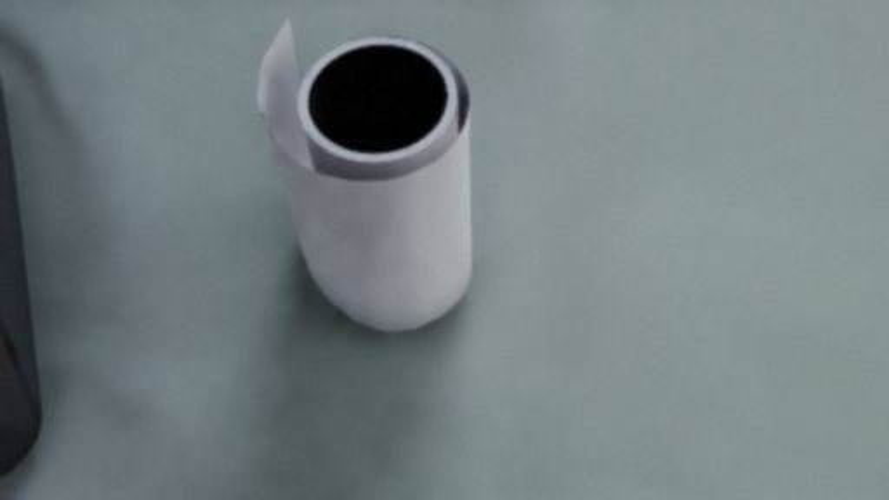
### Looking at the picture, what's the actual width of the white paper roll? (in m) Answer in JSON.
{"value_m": 0.033}

